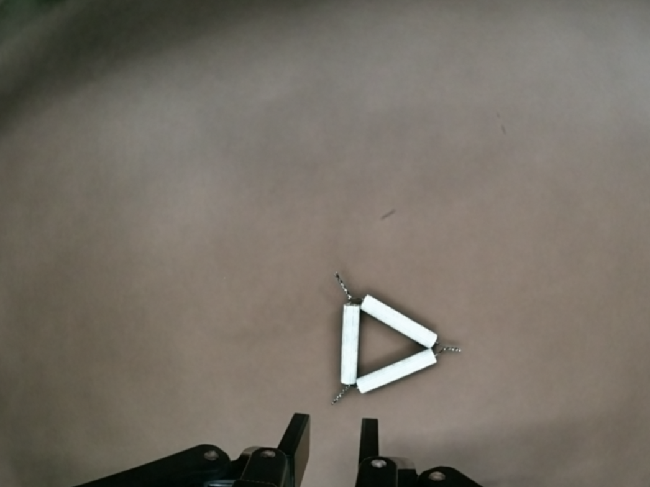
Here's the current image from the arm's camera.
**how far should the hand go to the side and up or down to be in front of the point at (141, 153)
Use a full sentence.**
To center the point at (141, 153) on the tool axis, the gripper moves 0.167 meters left and 0.162 meters up.

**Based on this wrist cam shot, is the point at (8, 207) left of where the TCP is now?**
Yes

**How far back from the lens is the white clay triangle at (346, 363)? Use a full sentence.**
The white clay triangle is at a depth of 0.247 meters.

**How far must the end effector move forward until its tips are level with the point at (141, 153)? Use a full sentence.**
Along the tool axis, the point at (141, 153) sits beyond the tool tip by 0.106 meters.

